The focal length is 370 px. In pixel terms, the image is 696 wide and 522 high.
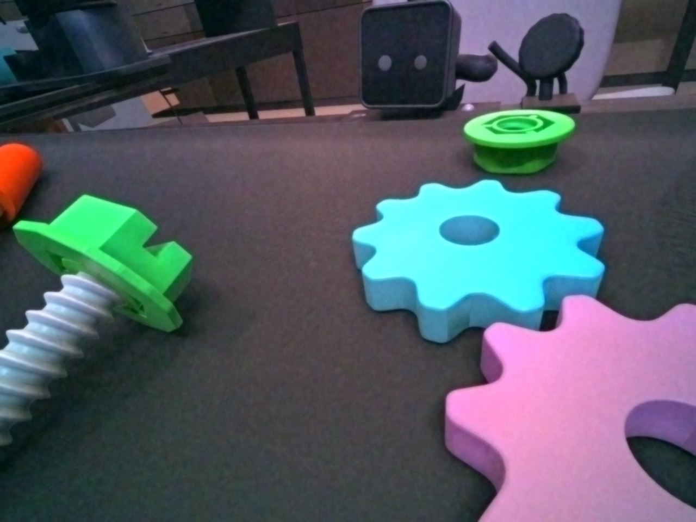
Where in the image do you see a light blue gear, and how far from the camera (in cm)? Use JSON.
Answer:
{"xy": [453, 285], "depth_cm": 6.9}

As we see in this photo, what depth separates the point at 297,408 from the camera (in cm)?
6.4

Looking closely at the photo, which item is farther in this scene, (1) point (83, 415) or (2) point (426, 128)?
(2) point (426, 128)

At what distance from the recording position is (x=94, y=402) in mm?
72

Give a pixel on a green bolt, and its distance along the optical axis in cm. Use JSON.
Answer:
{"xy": [99, 254], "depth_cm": 6.0}

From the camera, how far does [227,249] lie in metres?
0.112

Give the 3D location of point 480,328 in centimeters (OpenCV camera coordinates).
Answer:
(2.6, 1.3, 7.2)

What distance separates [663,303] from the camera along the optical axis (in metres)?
0.071

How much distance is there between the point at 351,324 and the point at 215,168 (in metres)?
0.129

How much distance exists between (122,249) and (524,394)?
70 millimetres

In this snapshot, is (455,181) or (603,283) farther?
(455,181)

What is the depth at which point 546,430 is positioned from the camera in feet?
0.149

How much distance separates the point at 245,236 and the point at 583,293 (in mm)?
91

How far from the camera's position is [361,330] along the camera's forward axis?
7.7cm

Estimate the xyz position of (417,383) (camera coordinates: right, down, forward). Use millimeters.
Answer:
(12, 22, 65)

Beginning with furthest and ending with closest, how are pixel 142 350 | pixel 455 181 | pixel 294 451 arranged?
pixel 455 181 > pixel 142 350 > pixel 294 451

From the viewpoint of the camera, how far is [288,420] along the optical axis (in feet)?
0.205

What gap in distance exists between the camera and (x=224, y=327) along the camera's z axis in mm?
84

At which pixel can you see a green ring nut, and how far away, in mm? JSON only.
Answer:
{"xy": [515, 141], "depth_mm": 113}
